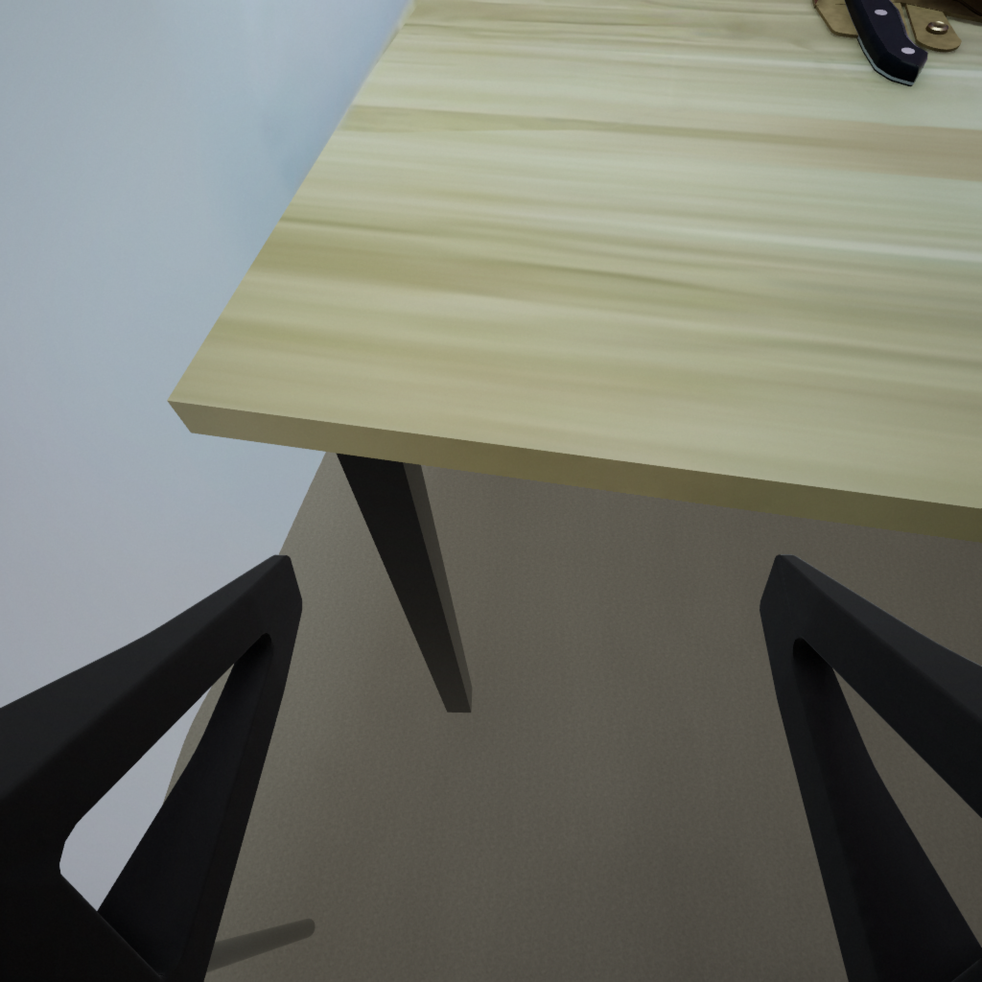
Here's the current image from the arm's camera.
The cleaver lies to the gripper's right.
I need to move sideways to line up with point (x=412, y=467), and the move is 2.6 inches to the left.
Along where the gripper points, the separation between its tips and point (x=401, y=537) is 9.1 inches.
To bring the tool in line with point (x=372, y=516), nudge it left.
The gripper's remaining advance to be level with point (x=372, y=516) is 8.6 inches.
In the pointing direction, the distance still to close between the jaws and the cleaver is 14.6 inches.
